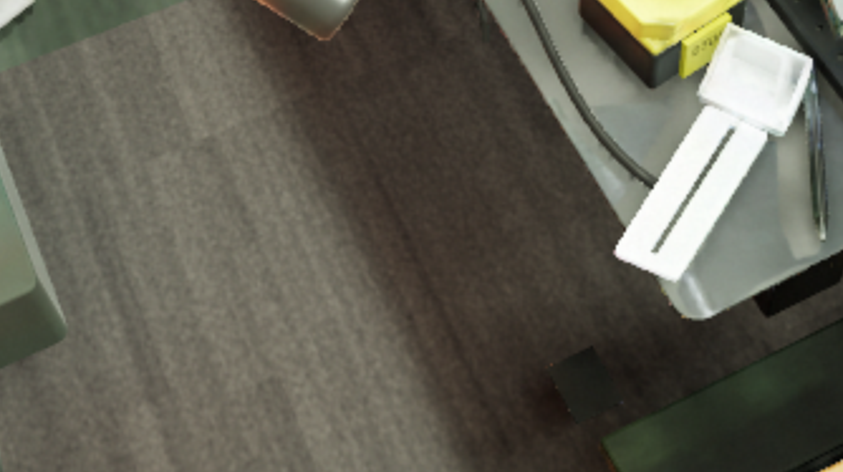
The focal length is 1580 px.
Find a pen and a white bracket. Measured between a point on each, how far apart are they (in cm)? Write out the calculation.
Pen: pixel (821, 188), depth ~ 95.3 cm
White bracket: pixel (755, 74), depth ~ 100.3 cm
Gap across the image ~ 7.3 cm
Depth gap = 100.3 - 95.3 = 5.0 cm
Total distance = sqrt(gap across the image**2 + depth gap**2) = sqrt(7.3**2 + 5.0**2) = 8.8 cm
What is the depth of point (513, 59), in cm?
189.5
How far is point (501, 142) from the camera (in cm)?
183.0
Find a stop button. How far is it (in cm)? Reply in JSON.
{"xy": [680, 8], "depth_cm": 97.0}
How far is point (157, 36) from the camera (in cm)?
195.2
